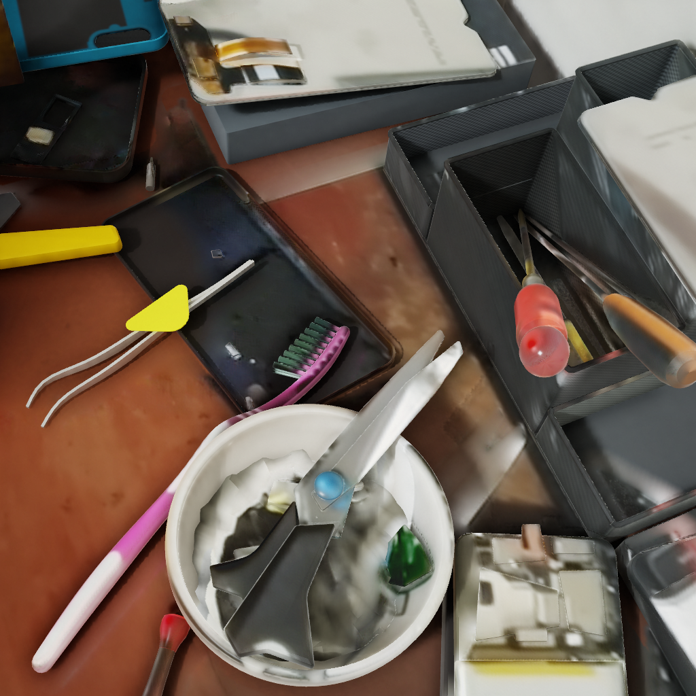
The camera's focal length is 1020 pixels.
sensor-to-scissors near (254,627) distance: 361 mm.
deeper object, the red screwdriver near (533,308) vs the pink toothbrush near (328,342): The pink toothbrush.
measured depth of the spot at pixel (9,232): 482 mm.
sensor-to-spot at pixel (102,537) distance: 414 mm.
